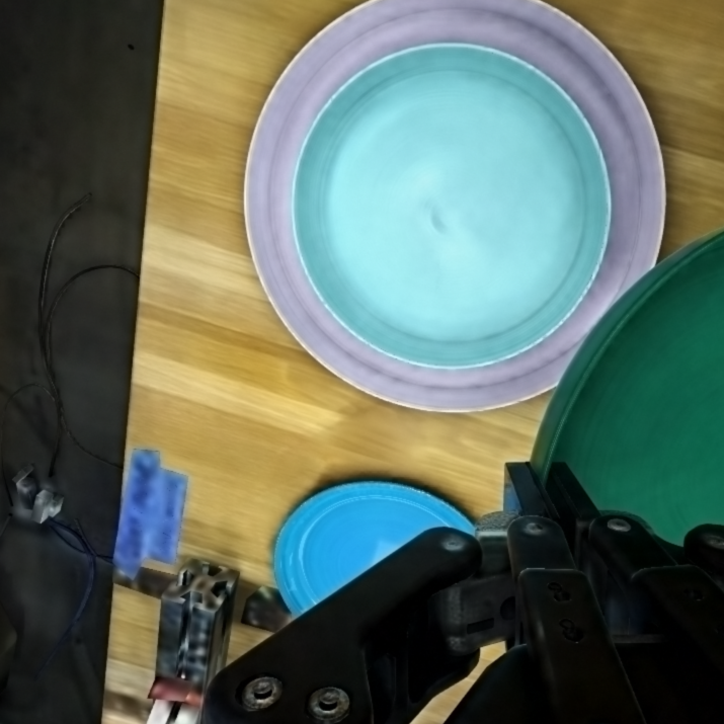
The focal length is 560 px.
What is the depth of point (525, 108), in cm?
31.5
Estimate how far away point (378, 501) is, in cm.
42.1
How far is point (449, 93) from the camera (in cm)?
31.7
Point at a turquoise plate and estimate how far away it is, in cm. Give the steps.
Location: (452, 149)
Opposite edges: (336, 91), (565, 320)
Size in pixels = sqrt((565 - 336)^2 + (320 - 91)^2) = 324 px
Real size: about 18.8 cm
Depth = focal length * real size / size in pixels = 560 * 18.8 / 324 = 32.5 cm
